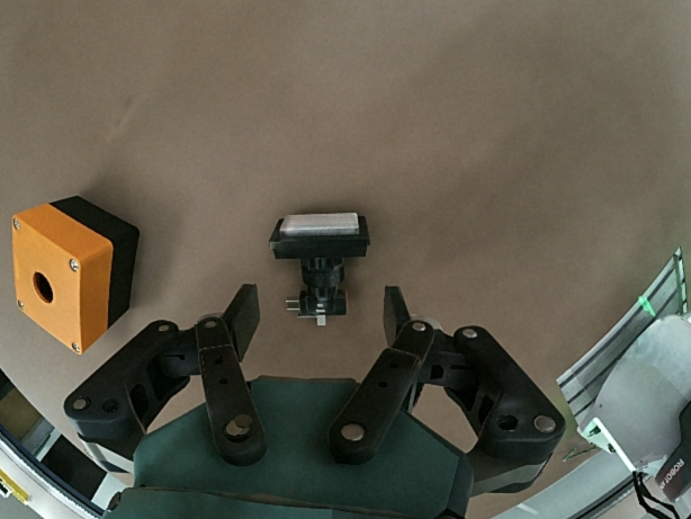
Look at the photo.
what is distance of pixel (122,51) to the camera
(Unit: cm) Around 14.4cm.
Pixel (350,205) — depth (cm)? Around 18.6cm.
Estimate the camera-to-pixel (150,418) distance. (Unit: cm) Around 8.9cm.
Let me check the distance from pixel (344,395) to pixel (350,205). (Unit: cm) Around 12.4cm.
